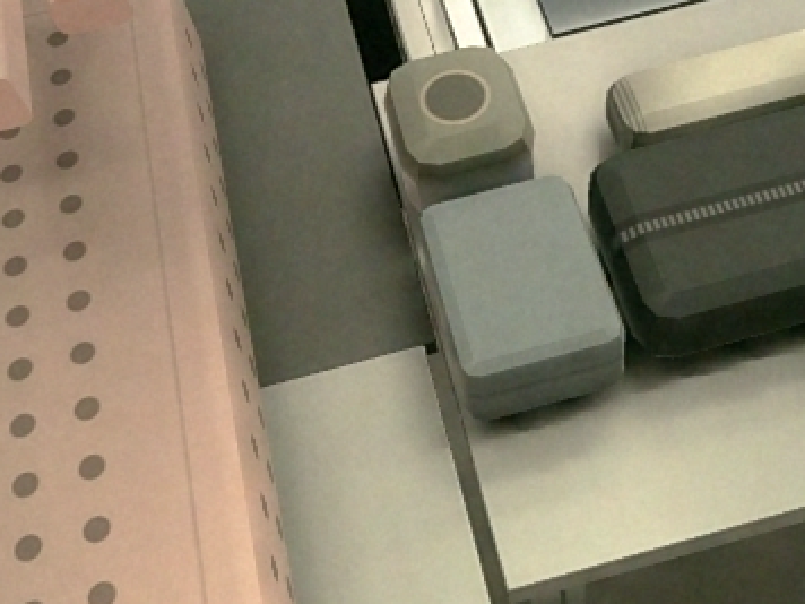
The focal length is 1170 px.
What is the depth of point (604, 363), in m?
0.327
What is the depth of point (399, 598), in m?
0.319
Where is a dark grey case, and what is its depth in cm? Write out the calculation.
Location: (720, 231)
Edges: (740, 122), (795, 325)
Apparent span = sqrt((795 - 740)^2 + (325 - 122)^2) = 210 px
True span: about 6.4 cm
Depth = focal length * true span / apparent span = 1170 * 6.4 / 210 = 35.7 cm
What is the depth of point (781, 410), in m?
0.339
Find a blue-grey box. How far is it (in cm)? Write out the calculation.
Location: (521, 277)
Edges: (495, 188), (553, 402)
Apparent span = sqrt((553 - 495)^2 + (402 - 188)^2) = 222 px
True span: about 6.5 cm
Depth = focal length * true span / apparent span = 1170 * 6.5 / 222 = 34.3 cm
